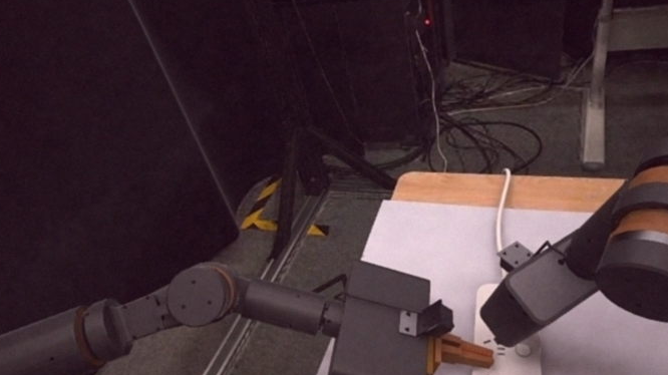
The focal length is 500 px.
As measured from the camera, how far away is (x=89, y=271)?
141.9 centimetres

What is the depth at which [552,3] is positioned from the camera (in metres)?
1.838

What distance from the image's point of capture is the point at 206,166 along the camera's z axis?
1.627 metres

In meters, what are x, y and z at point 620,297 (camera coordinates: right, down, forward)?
(0.156, 0.060, 0.269)

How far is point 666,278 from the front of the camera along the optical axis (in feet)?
0.777

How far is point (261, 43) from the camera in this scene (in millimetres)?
1549

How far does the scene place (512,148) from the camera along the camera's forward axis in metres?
1.898

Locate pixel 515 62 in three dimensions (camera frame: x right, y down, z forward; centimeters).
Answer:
(76.7, -52.9, 210.5)

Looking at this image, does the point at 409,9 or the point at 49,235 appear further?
the point at 409,9

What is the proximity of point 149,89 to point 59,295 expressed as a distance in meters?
0.614

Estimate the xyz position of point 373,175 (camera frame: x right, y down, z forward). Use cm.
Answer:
(14.2, -4.1, 177.6)

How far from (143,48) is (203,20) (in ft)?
1.160

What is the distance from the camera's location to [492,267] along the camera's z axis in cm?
64.6

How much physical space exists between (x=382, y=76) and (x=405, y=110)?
162 mm

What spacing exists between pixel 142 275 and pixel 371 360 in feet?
4.225

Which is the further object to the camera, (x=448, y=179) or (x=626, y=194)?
(x=448, y=179)

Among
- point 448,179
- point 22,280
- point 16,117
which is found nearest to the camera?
point 448,179

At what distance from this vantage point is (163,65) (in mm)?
1516

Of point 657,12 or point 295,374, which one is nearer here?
point 295,374

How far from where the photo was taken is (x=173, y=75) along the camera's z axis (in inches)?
61.94

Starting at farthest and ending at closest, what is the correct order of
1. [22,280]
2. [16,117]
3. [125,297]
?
[125,297]
[22,280]
[16,117]

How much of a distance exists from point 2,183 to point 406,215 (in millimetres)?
983

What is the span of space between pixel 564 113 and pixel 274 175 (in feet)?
3.977
